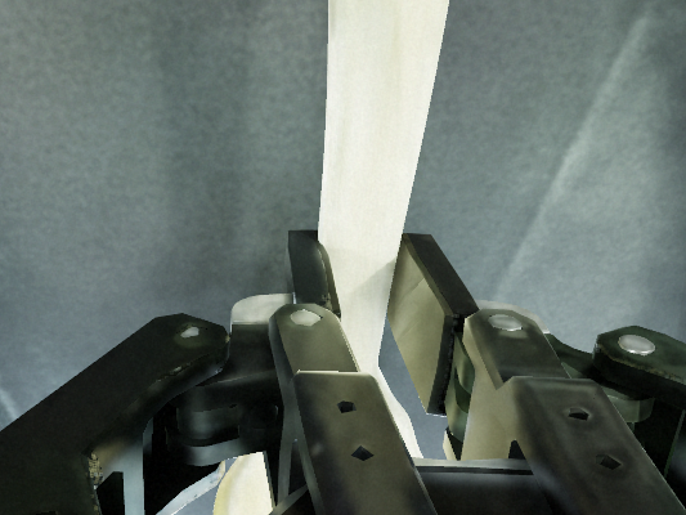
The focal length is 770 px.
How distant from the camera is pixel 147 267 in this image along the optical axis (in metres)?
0.22

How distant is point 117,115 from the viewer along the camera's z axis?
0.19 meters

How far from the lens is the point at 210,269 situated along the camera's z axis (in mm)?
224

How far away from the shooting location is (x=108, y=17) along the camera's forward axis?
0.589 feet

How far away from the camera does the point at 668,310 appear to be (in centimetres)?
26.0

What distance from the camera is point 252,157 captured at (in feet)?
0.68

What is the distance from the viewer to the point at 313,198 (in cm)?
21.7

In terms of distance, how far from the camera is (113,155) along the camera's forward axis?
0.20 m

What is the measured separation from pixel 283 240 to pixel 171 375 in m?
0.12

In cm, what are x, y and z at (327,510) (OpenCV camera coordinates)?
(-0.2, 2.6, 8.1)

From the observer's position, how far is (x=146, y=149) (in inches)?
7.86

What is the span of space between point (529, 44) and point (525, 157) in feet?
0.10

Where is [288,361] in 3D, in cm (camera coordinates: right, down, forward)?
(-0.8, 1.5, 11.1)

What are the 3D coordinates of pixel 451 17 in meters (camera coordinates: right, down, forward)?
(0.025, -0.058, 0.196)

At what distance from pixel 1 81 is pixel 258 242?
8.2 centimetres
